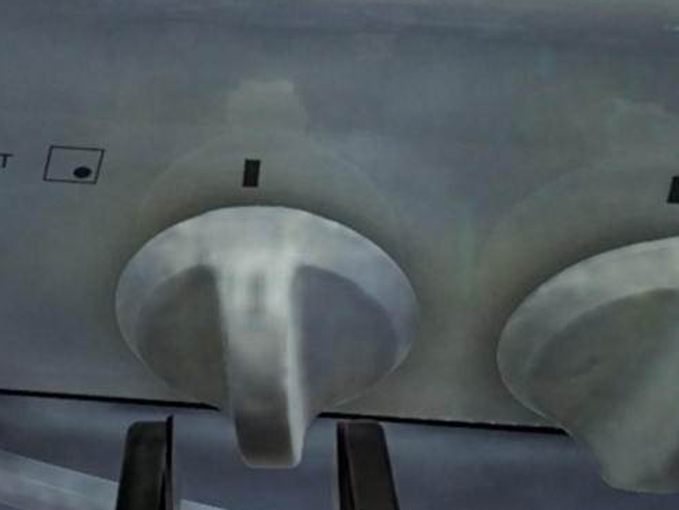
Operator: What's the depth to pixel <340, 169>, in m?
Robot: 0.133 m
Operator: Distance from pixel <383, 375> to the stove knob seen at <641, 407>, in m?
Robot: 0.046 m
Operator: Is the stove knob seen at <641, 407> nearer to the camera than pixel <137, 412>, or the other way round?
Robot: The stove knob seen at <641, 407>
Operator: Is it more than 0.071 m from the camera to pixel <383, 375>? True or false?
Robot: True
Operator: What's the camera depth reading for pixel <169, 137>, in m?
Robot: 0.126 m
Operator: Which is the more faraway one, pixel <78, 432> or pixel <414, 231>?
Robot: Pixel <78, 432>
